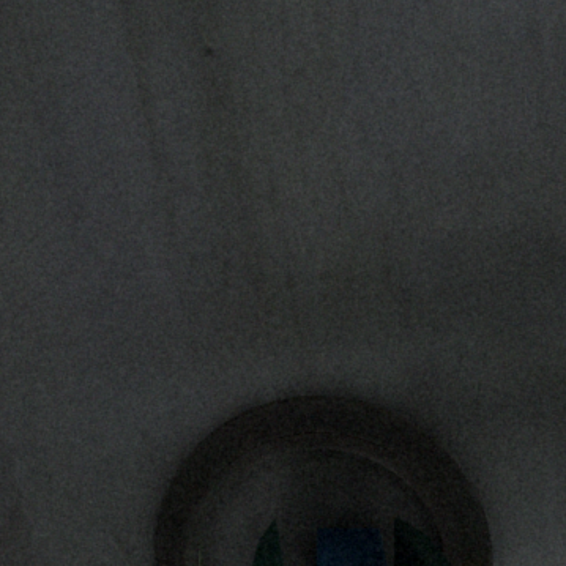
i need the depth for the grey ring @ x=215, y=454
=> That's 102 mm.
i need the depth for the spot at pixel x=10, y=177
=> That's 109 mm.
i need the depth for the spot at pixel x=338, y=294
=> That's 98 mm.
